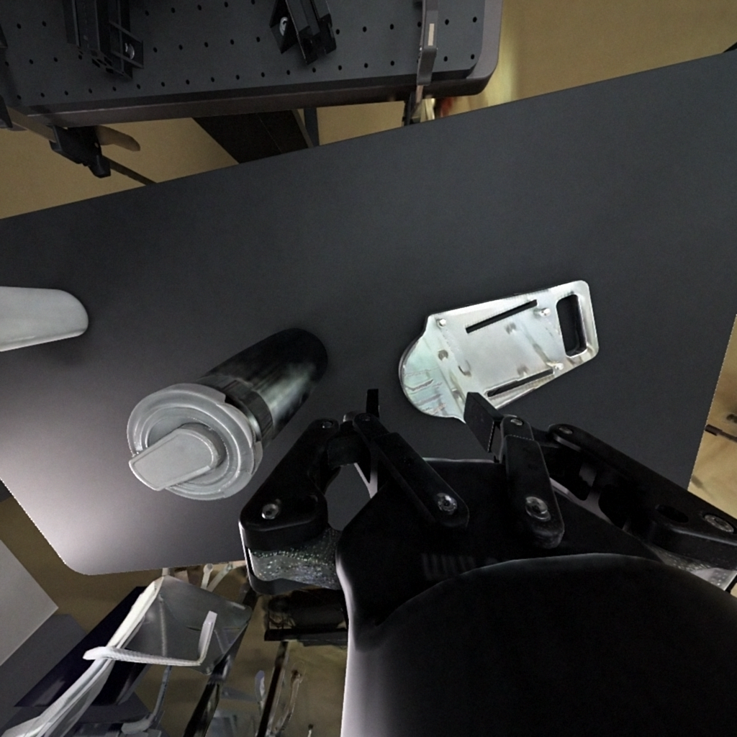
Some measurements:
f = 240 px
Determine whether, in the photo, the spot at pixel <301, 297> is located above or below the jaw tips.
above
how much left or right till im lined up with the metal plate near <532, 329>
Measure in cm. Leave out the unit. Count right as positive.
19
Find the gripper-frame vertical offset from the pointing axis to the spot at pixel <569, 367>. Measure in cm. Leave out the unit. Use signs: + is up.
-3
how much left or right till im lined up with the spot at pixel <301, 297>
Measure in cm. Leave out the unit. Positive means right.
-14
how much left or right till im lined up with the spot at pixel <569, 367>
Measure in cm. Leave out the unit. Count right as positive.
26
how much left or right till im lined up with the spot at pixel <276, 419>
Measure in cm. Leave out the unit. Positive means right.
-11
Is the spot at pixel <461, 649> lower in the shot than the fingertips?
yes
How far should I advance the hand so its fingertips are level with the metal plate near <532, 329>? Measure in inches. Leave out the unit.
8
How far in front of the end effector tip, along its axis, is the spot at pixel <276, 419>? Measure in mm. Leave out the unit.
25
